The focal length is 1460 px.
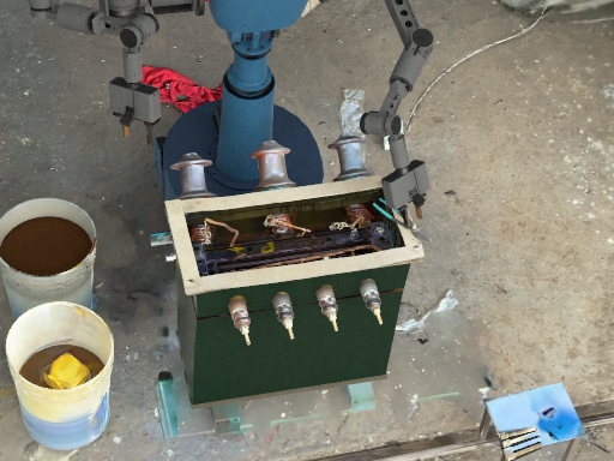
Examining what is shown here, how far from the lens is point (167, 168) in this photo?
470.5cm

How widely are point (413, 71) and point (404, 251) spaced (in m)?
0.496

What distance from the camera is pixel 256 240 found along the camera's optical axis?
13.909ft

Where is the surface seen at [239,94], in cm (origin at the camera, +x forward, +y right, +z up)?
(443.5, -20.6, 41.5)

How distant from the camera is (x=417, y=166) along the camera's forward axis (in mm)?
4015

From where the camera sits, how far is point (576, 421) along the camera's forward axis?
429.6cm

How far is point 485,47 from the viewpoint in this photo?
18.166 feet

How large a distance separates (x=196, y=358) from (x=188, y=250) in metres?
0.376

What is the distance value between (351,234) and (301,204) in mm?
170

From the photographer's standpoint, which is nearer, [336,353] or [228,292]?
[228,292]

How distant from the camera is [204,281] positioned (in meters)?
3.919

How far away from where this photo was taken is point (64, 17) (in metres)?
3.804

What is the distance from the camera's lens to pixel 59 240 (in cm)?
446.4

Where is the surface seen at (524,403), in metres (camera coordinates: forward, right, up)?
(4.322, 0.646, -0.515)

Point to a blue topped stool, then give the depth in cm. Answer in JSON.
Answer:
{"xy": [510, 413], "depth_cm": 429.8}

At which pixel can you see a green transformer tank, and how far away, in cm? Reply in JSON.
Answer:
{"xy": [241, 321], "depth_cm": 397.2}

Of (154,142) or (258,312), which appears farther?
(154,142)

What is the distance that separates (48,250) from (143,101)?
2.776ft

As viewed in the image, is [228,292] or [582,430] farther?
[582,430]
